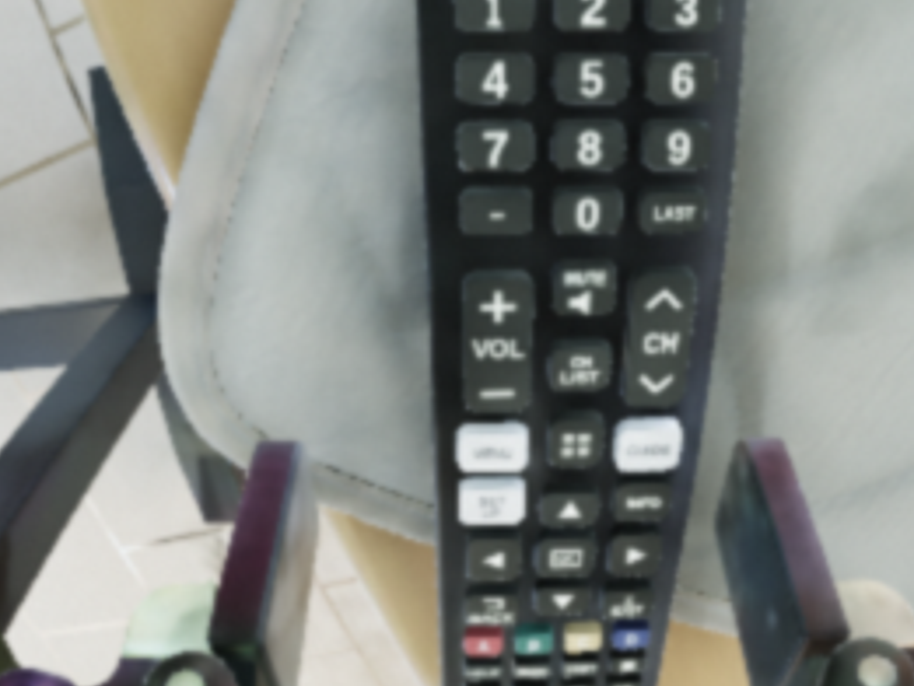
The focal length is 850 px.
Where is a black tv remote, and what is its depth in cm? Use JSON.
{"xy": [600, 295], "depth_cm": 11.4}
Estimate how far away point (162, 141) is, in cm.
14.1
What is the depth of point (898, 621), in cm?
9.7
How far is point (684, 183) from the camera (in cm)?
11.0
